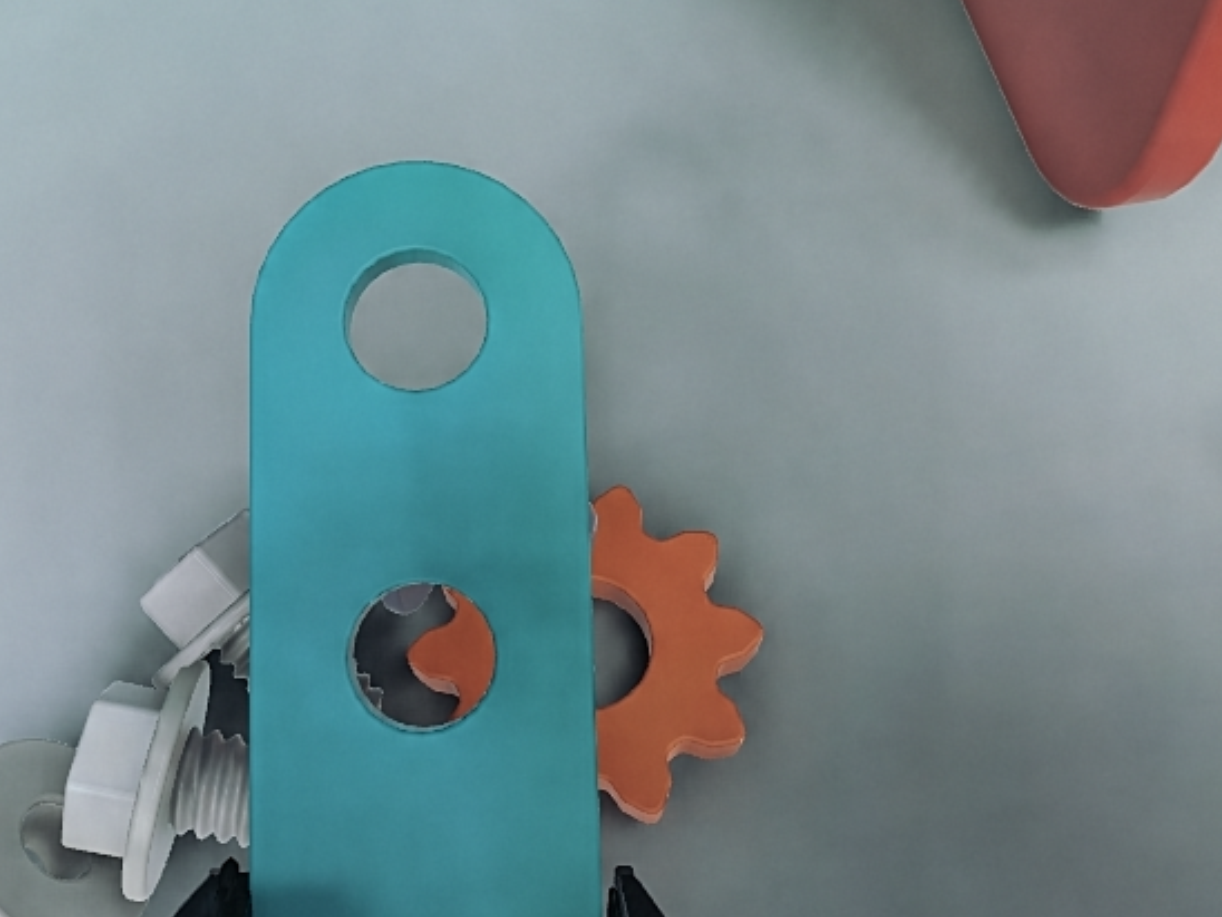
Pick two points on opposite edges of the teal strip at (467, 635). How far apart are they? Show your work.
Physical span ≈ 3.5 cm
Endpoints: (249, 642), (592, 631)
Span in the image = √((592 − 249)² + (642 − 631)²) = 343 px
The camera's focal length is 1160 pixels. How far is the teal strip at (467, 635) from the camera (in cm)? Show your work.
Depth = focal length × physical span / span in the image = 1160 × 3.5 / 343 = 11.8 cm
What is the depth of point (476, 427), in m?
0.120
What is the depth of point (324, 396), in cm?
12.1
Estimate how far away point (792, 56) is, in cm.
24.2
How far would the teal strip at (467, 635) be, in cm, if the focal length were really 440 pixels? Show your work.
Depth = focal length × physical span / span in the image = 440 × 3.5 / 343 = 4.5 cm
